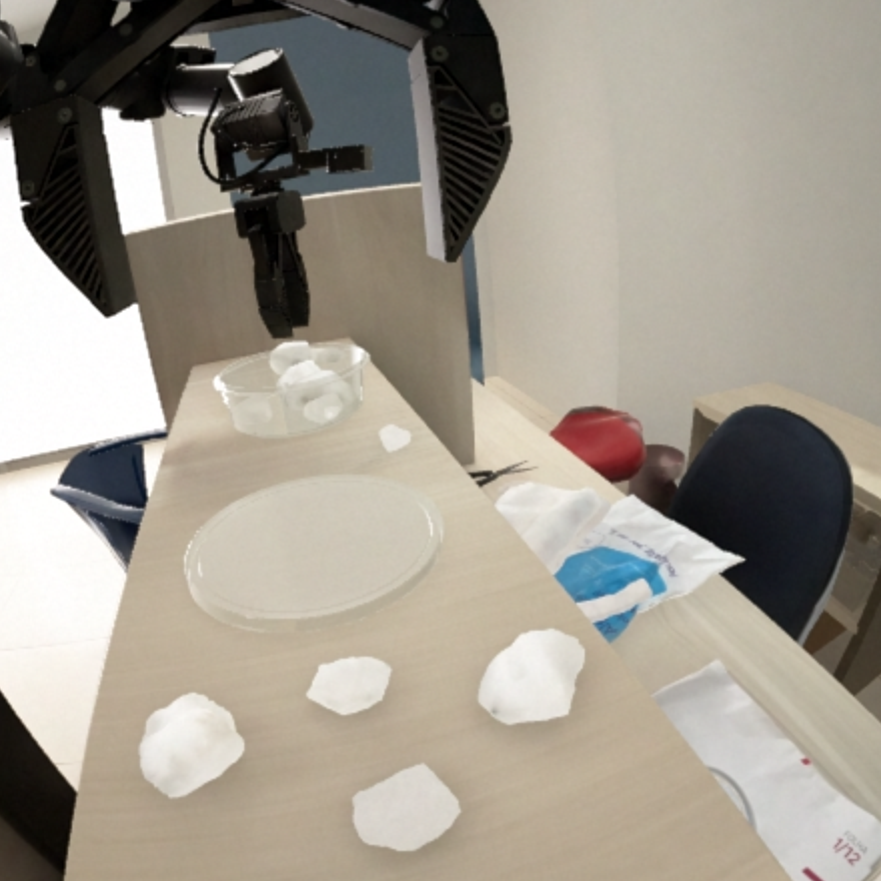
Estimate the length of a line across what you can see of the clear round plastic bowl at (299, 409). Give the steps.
True size ≈ 13.2 cm
Opposite edges: (226, 404), (364, 377)
Size in pixels = √((364 − 226)² + (404 − 377)²) = 141 px
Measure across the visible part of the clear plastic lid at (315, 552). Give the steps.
True size ≈ 15.2 cm
Opposite edges: (186, 579), (444, 527)
Size in pixels = √((444 − 186)² + (579 − 527)²) = 263 px
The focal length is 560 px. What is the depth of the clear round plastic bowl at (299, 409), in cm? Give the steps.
Depth = focal length × true size ÷ size in pixels = 560 × 13.2 ÷ 141 = 52.4 cm
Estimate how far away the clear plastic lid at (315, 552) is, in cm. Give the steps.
Depth = focal length × true size ÷ size in pixels = 560 × 15.2 ÷ 263 = 32.4 cm
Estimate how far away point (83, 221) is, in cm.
15.0
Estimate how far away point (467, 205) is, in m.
0.162
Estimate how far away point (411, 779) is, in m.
0.165
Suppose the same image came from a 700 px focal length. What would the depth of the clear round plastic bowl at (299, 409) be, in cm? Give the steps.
Depth = focal length × true size ÷ size in pixels = 700 × 13.2 ÷ 141 = 65.5 cm
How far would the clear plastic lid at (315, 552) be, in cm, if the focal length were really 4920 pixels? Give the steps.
Depth = focal length × true size ÷ size in pixels = 4920 × 15.2 ÷ 263 = 284.3 cm
